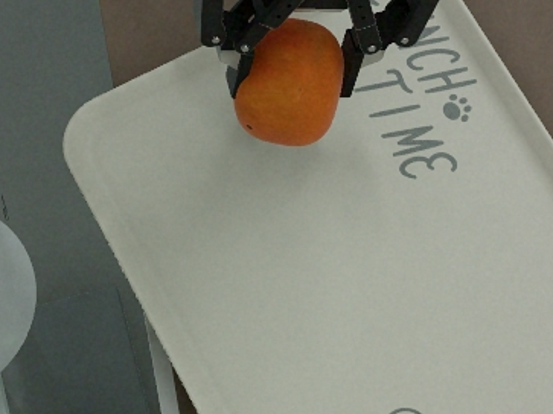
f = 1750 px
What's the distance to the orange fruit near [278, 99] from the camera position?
0.987m

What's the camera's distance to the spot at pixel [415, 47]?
1.096m

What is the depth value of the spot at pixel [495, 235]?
1.049m

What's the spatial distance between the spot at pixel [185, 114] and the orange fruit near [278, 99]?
0.111m

